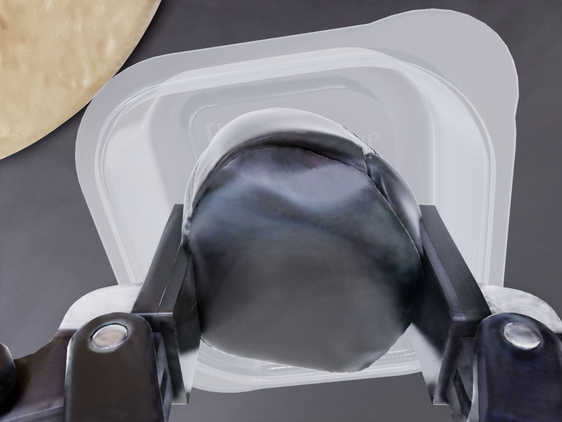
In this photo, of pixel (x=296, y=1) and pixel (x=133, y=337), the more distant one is pixel (x=296, y=1).
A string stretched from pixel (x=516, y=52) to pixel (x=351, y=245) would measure 72 mm.
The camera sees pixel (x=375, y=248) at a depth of 90 mm.
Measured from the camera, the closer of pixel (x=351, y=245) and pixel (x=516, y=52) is pixel (x=351, y=245).
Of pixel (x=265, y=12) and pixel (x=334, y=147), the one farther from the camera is pixel (x=265, y=12).
